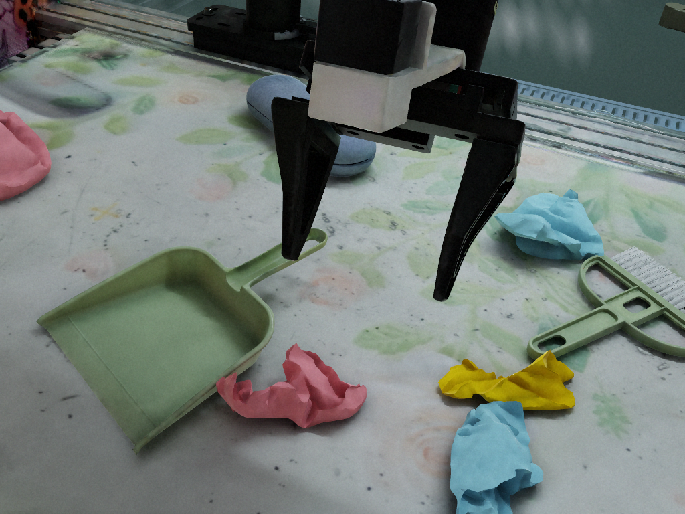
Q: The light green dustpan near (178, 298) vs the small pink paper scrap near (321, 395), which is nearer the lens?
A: the small pink paper scrap
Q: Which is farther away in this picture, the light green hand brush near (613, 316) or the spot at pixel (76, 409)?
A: the light green hand brush near (613, 316)
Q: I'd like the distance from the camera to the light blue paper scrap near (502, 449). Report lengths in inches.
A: approx. 15.1 in
